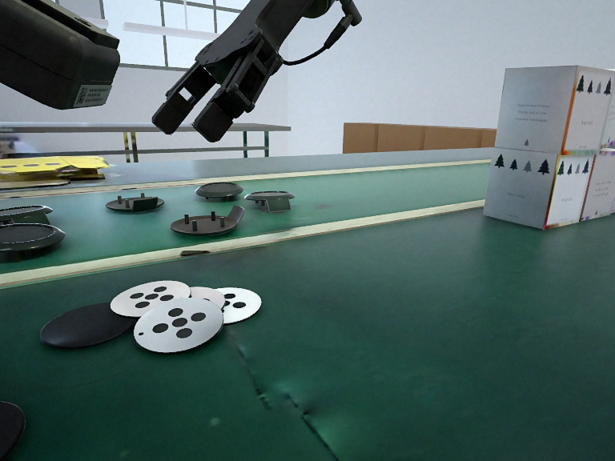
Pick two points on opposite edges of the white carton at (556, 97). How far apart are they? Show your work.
Real size ≈ 11.1 cm
Opposite edges: (550, 151), (560, 65)
Size in pixels = sqrt((560 - 550)^2 + (151 - 65)^2) = 87 px
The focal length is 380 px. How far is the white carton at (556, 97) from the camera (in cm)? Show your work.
Depth = focal length * real size / size in pixels = 380 * 11.1 / 87 = 48.5 cm
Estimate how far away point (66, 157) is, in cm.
96.8
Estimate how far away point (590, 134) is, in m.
0.54
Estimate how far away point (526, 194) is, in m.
0.56
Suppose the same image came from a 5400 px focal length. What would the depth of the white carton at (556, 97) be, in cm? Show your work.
Depth = focal length * real size / size in pixels = 5400 * 11.1 / 87 = 689.0 cm
